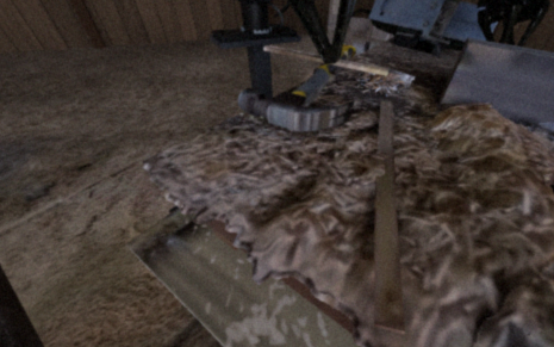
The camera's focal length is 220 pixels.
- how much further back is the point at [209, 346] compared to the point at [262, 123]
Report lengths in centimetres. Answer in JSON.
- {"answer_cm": 28.9}
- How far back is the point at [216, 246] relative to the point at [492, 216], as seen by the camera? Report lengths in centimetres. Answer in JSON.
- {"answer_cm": 20.4}
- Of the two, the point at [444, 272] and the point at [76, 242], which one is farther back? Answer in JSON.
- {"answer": "point at [76, 242]"}
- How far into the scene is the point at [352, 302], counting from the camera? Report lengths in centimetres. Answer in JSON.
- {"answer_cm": 13.0}
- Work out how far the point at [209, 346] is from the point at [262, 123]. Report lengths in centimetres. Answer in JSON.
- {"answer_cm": 55.6}
